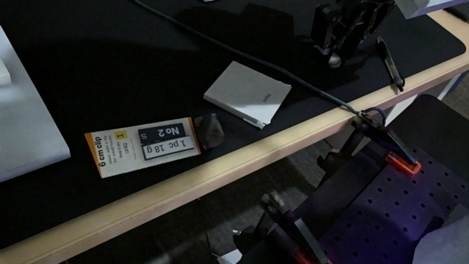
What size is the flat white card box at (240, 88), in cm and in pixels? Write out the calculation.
Actual span ≈ 8.9 cm
Endpoints: (219, 77), (277, 108)
Span in pixels = √((277 − 219)² + (108 − 77)²) = 66 px
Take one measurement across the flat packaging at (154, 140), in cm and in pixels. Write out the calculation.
Actual span ≈ 11.7 cm
Endpoints: (93, 156), (194, 131)
Span in pixels = √((194 − 93)² + (156 − 131)²) = 104 px
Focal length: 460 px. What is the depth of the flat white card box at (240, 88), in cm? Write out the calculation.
Distance from the camera = focal length × actual span / span in pixels = 460 × 8.9 / 66 = 62.0 cm
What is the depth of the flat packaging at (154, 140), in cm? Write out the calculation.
Distance from the camera = focal length × actual span / span in pixels = 460 × 11.7 / 104 = 51.8 cm
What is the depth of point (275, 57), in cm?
66.9
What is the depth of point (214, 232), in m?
1.314
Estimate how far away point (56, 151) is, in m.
0.466
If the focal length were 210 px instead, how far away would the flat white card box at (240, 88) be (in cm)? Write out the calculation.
Distance from the camera = focal length × actual span / span in pixels = 210 × 8.9 / 66 = 28.3 cm
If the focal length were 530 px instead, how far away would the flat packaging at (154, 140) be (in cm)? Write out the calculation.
Distance from the camera = focal length × actual span / span in pixels = 530 × 11.7 / 104 = 59.6 cm
